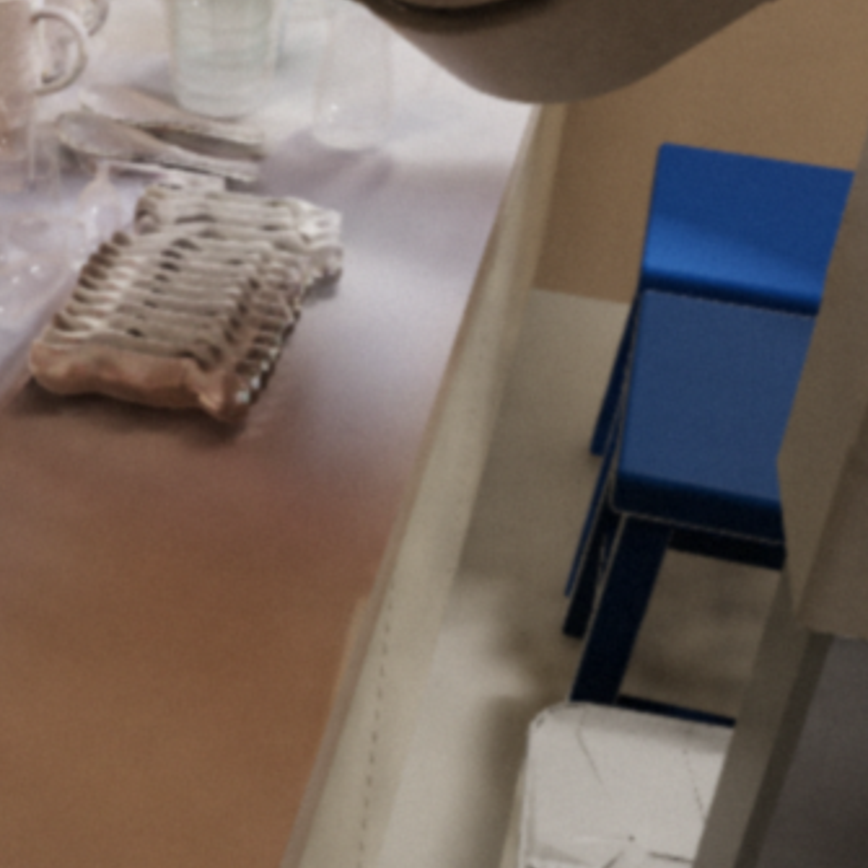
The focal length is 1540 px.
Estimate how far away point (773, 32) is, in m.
2.14
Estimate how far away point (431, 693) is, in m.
1.69
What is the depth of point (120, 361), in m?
0.70
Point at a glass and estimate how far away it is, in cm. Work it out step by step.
Pixel: (221, 81)
Edge pixels: (166, 35), (277, 46)
Size in the image = √((277 − 166)² + (46 − 35)²) = 112 px
Real size ≈ 7.0 cm
Distance = focal length × real size ÷ size in the image = 1540 × 7.0 ÷ 112 = 96.2 cm
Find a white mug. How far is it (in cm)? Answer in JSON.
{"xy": [1, 6], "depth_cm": 88.4}
